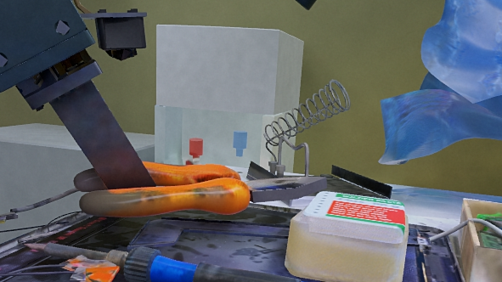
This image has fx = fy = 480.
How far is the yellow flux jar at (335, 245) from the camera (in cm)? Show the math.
Real size ≈ 5.5 cm
Endpoints: (287, 239), (405, 254)
Apparent size = √((405 - 287)² + (254 - 239)²) = 119 px
Depth = focal length × real size / apparent size = 480 × 5.5 / 119 = 22.2 cm
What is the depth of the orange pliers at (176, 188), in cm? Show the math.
Real size ≈ 15.2 cm
Endpoints: (79, 191), (326, 184)
Apparent size = √((326 - 79)² + (191 - 184)²) = 247 px
Depth = focal length × real size / apparent size = 480 × 15.2 / 247 = 29.5 cm
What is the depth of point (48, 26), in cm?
18.7
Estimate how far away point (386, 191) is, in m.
0.448
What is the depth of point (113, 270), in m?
0.201
